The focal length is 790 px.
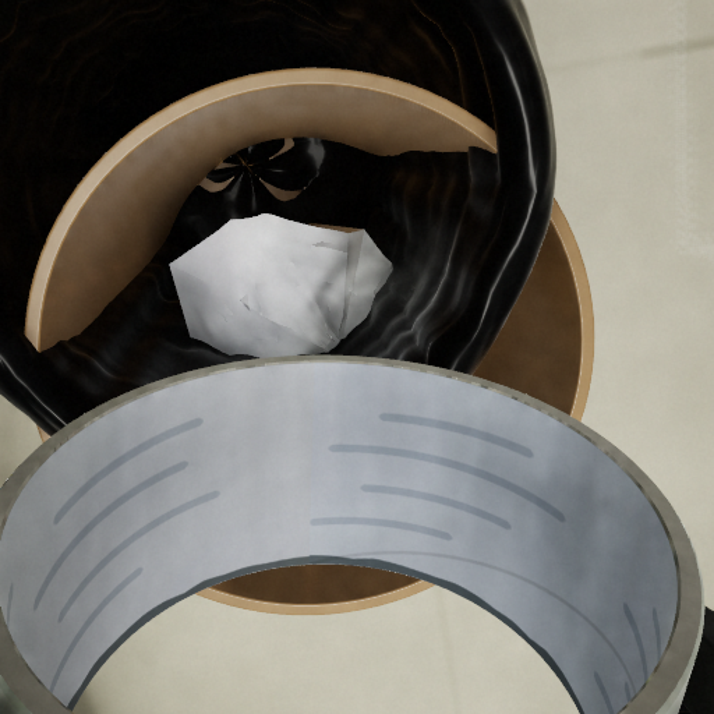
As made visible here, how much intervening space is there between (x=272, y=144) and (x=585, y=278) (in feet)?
0.93

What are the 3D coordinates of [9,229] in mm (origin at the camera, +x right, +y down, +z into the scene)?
(-159, -58, 359)

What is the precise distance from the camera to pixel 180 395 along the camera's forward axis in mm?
120

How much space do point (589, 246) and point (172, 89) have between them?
0.33 meters

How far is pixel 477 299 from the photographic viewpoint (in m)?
0.34

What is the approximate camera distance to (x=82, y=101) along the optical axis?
1.428 feet

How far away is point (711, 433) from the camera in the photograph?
0.66 metres

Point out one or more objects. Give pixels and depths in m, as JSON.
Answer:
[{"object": "white paper waste", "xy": [321, 296], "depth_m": 0.433}, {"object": "hollow cylinder", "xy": [530, 529], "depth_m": 0.124}, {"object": "waste bin", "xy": [198, 135], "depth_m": 0.383}]

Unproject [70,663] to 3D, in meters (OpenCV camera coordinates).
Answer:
(-0.041, 0.044, 0.112)

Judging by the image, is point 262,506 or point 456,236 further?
point 456,236

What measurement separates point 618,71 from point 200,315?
0.36m

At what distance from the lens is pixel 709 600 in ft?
2.33

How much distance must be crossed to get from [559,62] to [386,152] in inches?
6.55

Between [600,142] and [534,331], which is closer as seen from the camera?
[534,331]

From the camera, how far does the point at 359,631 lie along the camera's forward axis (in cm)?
68.1

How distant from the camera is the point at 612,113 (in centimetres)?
57.9

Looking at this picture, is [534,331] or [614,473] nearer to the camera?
[614,473]

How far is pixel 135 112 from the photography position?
52.3cm
